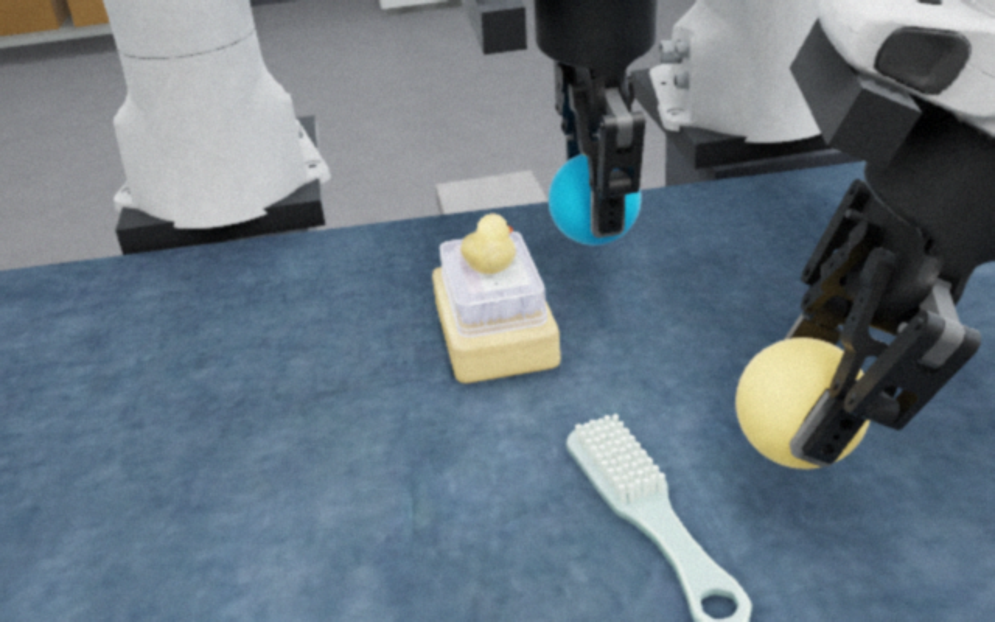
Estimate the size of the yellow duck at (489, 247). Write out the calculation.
Physical size ≈ 3.7 cm
Edges: (470, 267), (510, 227)
Size in pixels = √((510 − 470)² + (267 − 227)²) = 57 px
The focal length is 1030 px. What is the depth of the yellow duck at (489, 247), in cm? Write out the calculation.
Depth = focal length × physical size / size in pixels = 1030 × 3.7 / 57 = 66.9 cm
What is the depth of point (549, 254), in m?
0.807
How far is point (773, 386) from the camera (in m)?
0.490
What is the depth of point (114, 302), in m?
0.798
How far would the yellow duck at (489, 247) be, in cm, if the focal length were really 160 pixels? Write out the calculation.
Depth = focal length × physical size / size in pixels = 160 × 3.7 / 57 = 10.4 cm
